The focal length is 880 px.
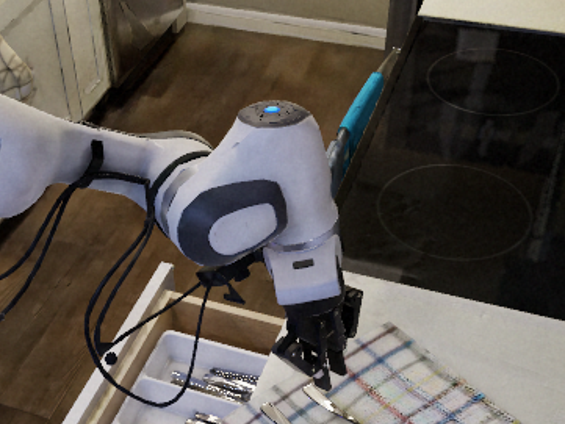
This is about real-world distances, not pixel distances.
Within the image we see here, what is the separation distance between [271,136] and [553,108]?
887 millimetres

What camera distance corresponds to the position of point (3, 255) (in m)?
2.608

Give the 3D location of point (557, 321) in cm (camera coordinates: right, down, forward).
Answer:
(35.9, 14.5, 120.0)

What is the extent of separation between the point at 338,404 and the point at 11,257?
1.763 meters

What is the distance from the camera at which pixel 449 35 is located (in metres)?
1.784

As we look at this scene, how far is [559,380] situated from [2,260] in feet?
6.201

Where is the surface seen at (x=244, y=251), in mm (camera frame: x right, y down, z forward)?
(-37, 38, 851)

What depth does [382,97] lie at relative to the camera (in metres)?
1.606

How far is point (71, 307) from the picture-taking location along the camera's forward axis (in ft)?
8.031

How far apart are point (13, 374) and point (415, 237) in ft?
4.452

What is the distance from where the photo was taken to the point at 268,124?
2.760ft

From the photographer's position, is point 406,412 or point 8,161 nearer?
point 8,161

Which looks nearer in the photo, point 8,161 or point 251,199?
point 8,161

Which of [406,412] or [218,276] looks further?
[406,412]

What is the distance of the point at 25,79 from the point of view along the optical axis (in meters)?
2.332

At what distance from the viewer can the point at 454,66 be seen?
5.560 ft

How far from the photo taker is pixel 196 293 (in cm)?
249.7
